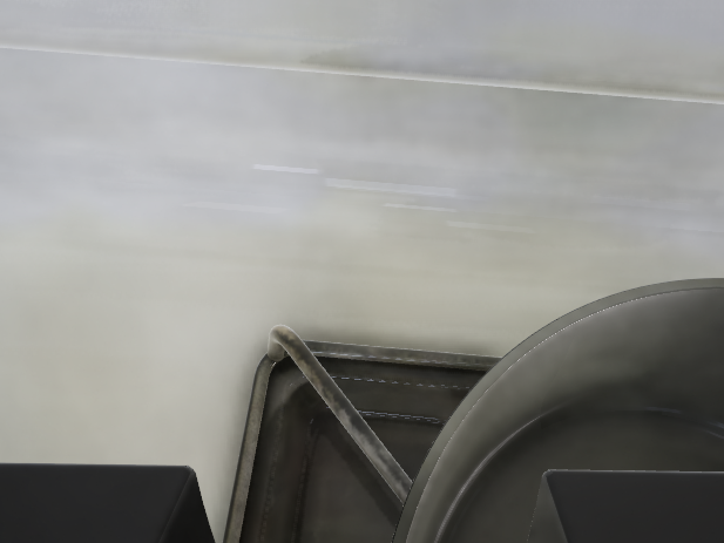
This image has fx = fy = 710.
Input: What depth would a depth sensor at the camera report for the point at (654,151) (metres)? Number only.
Output: 0.270
Input: What's the depth to the burner grate at (356,426) (metres)? Number only.
Output: 0.239
Input: What's the camera's distance to the point at (286,100) (metres)? Number only.
Output: 0.268
